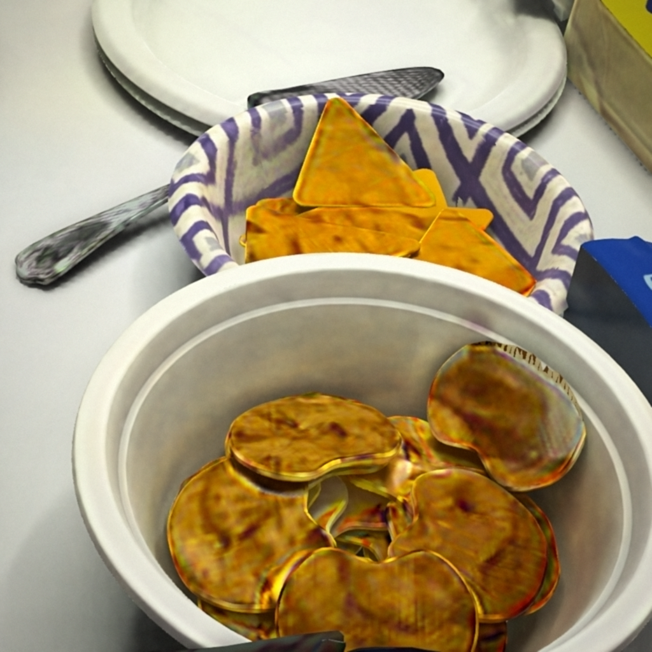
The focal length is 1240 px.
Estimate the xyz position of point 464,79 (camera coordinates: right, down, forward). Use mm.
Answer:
(65, -115, 577)

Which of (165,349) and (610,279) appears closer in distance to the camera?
(165,349)

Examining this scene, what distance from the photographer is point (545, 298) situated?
40.4 centimetres

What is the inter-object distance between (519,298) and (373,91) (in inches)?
7.85

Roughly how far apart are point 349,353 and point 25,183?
0.574 feet

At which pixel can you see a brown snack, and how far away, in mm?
(526, 420), 353 mm

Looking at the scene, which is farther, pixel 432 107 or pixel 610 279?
pixel 432 107

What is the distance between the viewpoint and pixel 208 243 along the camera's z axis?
0.41m

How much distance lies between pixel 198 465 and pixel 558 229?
16.2 cm

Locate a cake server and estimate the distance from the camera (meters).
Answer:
(50, 248), 0.445 meters

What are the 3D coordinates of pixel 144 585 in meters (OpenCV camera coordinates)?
(-0.040, 0.058, 0.275)

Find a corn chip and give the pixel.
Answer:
(360,158)

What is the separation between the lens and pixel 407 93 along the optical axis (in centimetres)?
54.0

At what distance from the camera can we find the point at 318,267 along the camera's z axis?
36.7 centimetres

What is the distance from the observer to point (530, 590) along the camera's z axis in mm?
322

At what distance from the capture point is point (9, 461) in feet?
1.24

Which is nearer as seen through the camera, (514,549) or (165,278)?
(514,549)

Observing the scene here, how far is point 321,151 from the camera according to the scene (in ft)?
1.54

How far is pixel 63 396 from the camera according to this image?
0.40 meters

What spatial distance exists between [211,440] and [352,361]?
5.0 cm
